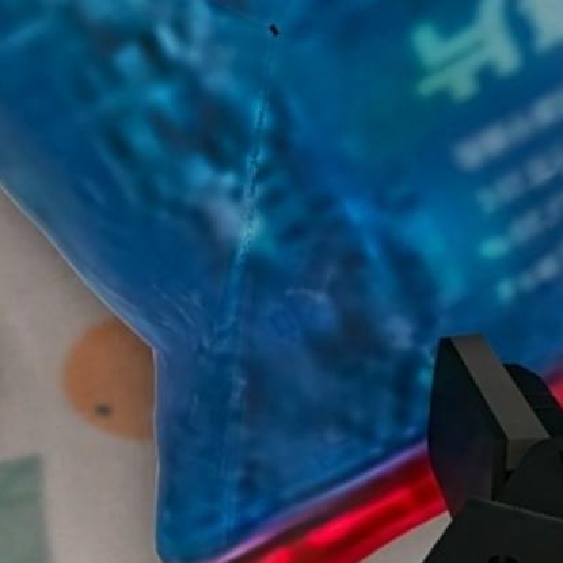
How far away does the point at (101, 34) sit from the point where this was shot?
About 12.3 cm
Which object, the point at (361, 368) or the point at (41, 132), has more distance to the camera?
The point at (361, 368)
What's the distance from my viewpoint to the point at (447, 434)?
About 14.5 cm
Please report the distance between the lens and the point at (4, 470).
About 17.8 cm
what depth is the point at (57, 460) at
About 17.7 cm
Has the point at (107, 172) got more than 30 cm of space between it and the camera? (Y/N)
N
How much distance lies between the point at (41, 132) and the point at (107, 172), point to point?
About 1.0 cm
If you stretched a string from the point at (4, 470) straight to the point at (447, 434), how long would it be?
About 7.9 cm
